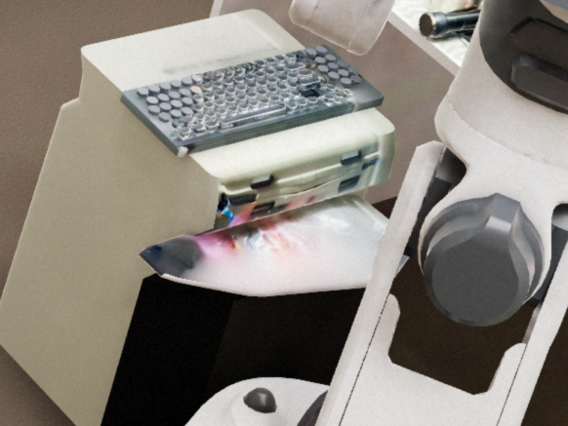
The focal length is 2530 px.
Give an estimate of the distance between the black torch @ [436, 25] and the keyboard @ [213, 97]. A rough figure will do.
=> Estimated: 0.3 m.
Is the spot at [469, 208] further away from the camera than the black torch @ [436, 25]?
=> No.
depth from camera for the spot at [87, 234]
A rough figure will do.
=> I'd estimate 3.7 m.
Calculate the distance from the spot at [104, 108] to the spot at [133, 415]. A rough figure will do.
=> Around 0.4 m, point to point.
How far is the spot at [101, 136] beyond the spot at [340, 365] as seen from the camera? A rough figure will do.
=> 0.5 m, approximately.
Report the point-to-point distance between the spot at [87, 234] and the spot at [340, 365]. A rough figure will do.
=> It's about 0.7 m.
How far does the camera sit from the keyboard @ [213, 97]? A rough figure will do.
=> I'd say 3.6 m.
